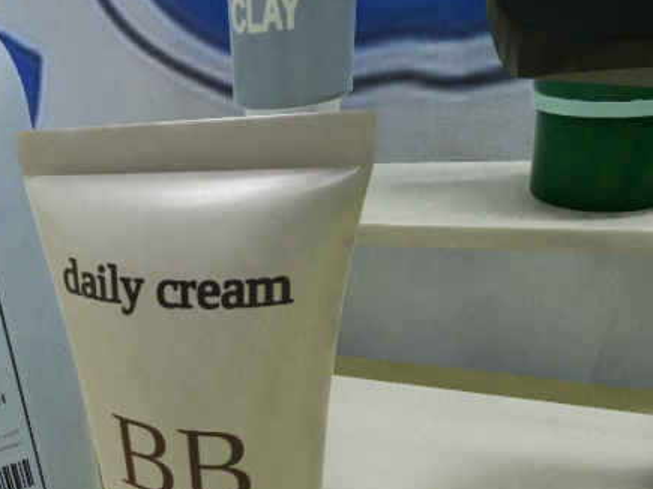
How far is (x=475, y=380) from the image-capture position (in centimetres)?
33.5

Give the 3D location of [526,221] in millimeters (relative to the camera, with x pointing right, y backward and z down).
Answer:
(39, -173, -2)

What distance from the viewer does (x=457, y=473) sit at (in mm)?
152

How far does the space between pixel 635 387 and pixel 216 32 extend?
0.22 meters

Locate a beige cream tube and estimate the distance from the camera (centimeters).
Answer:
[177, 356], 8.6 centimeters

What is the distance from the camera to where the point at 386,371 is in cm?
34.1

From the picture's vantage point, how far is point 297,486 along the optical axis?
0.10 m

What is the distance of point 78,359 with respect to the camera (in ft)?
0.31

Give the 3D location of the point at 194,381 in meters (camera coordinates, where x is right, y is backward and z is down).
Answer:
(-0.017, -0.087, 0.018)

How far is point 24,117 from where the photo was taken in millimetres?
176

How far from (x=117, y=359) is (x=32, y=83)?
0.28 m

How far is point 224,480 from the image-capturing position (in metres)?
0.09

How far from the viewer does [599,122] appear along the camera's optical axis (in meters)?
0.17
